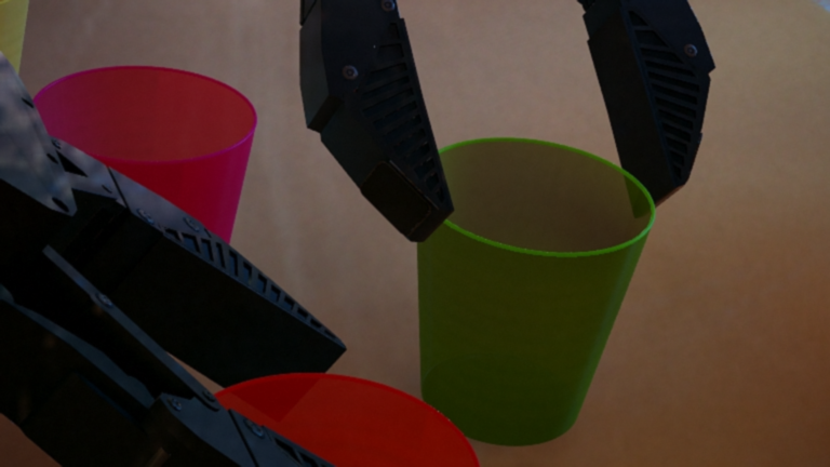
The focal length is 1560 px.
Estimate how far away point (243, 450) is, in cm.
28.7
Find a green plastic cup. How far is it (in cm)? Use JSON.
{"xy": [516, 376], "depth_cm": 48.9}
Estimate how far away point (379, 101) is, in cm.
46.4
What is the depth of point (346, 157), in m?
0.48
